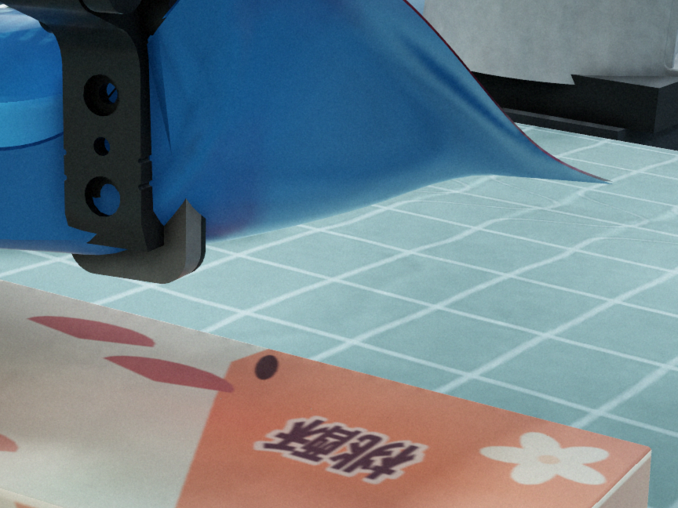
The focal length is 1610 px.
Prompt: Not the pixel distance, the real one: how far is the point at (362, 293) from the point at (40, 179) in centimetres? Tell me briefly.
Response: 26.5cm

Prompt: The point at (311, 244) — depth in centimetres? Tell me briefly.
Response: 56.6cm, roughly.

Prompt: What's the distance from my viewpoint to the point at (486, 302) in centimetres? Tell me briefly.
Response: Roughly 51.4cm.

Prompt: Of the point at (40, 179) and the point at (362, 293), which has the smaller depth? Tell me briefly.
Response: The point at (40, 179) is the nearer one.

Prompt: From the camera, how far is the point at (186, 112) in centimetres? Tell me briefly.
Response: 24.8cm from the camera.

